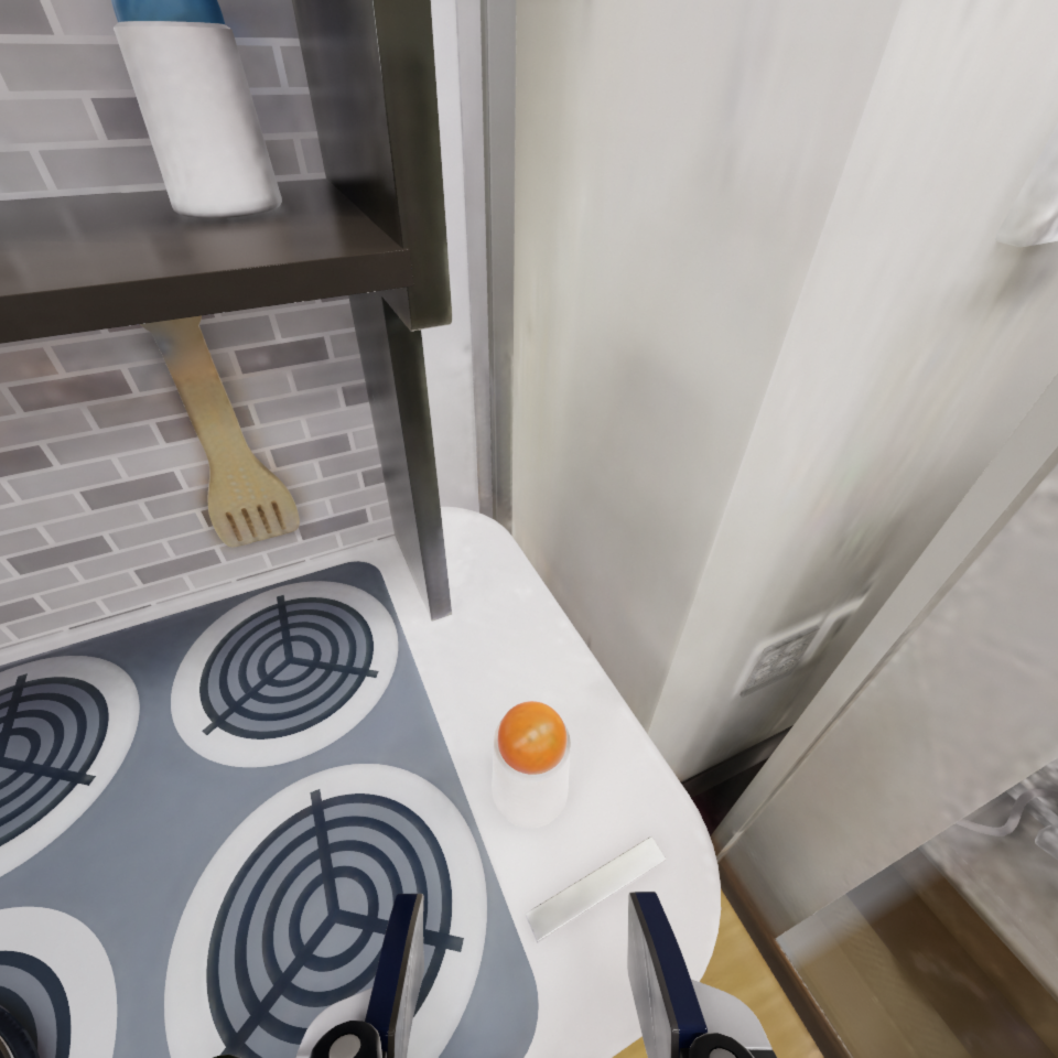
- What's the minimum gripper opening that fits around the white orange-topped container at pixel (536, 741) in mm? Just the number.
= 31
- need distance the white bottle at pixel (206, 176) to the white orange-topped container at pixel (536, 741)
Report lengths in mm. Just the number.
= 215
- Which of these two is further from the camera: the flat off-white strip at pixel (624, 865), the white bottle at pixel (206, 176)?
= flat off-white strip
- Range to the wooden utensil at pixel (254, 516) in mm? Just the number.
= 304
